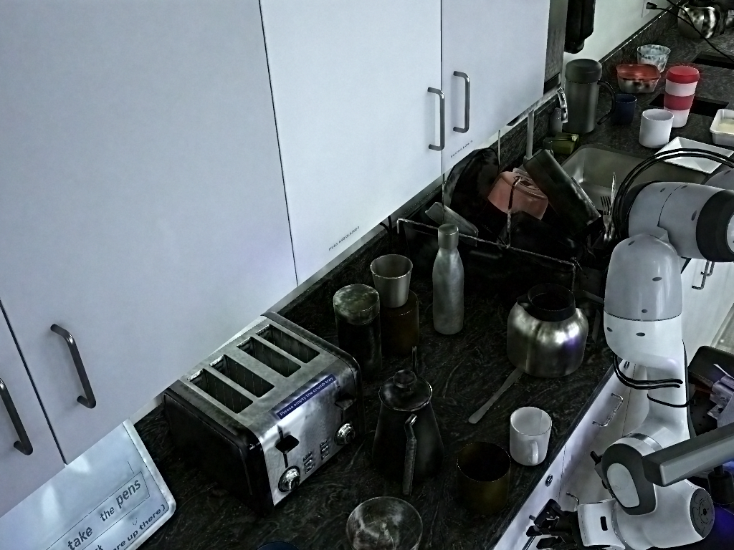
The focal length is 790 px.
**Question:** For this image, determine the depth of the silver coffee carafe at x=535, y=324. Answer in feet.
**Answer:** The silver coffee carafe at x=535, y=324 sits about 5.2ft away.

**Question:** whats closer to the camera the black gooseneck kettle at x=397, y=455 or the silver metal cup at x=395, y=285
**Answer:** The black gooseneck kettle is in front.

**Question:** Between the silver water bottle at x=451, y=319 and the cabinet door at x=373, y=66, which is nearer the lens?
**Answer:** It's the cabinet door.

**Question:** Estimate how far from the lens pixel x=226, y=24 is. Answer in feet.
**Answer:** 2.9ft, roughly.

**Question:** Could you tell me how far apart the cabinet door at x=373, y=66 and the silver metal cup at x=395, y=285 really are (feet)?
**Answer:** Roughly 1.9ft.

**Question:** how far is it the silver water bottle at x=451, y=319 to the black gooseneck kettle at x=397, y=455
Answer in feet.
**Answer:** It comes to 1.4ft.

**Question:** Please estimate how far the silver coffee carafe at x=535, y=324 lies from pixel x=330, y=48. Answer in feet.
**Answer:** approx 2.5ft

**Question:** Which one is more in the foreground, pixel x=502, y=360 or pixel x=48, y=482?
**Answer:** Pixel x=48, y=482 is nearer the lens.

